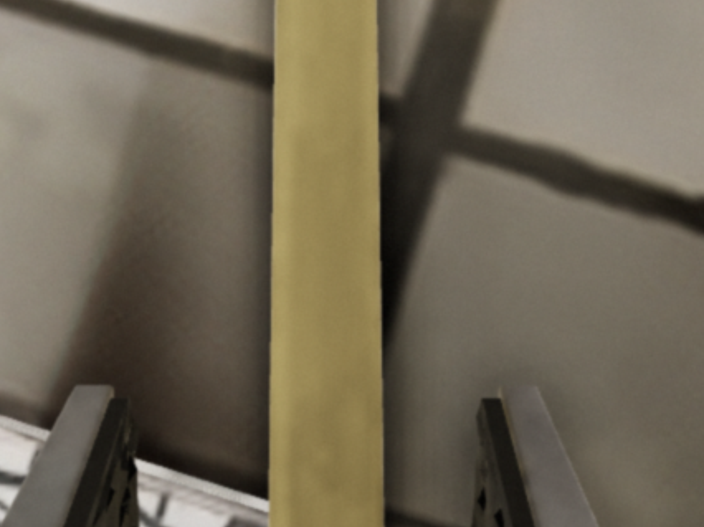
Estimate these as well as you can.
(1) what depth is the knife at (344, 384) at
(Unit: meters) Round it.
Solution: 0.15
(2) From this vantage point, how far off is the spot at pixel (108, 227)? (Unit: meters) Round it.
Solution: 0.16
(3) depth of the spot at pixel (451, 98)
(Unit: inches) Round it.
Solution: 6
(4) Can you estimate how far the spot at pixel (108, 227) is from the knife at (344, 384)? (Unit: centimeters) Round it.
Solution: 4
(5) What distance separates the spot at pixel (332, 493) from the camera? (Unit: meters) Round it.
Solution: 0.14
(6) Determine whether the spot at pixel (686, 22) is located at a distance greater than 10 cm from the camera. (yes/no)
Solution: yes
